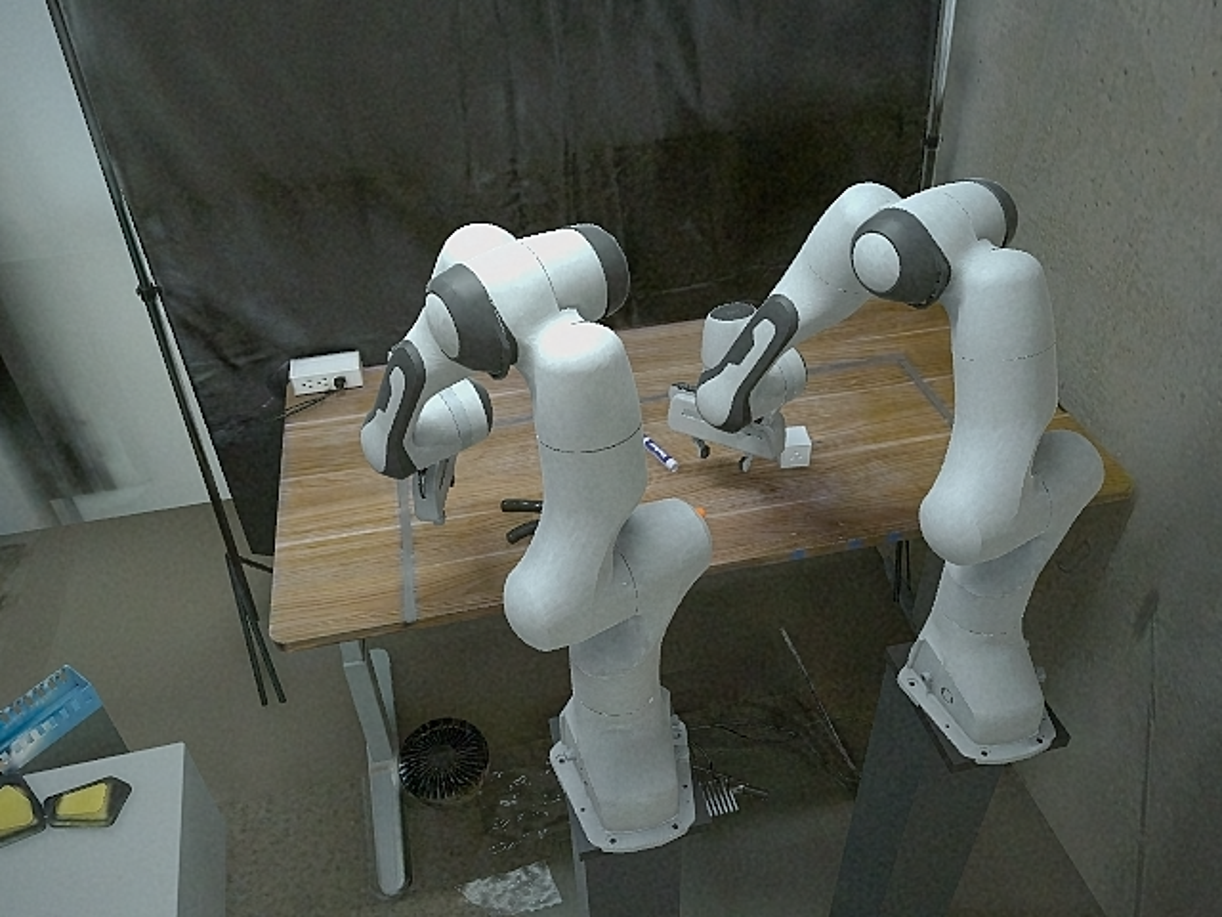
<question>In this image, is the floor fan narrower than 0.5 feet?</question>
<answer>no</answer>
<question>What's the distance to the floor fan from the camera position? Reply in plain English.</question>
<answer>The estimated depth of the floor fan from the camera is 7.4 feet.</answer>
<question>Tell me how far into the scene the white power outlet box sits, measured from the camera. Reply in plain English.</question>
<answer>The white power outlet box is at a depth of 6.6 feet.</answer>
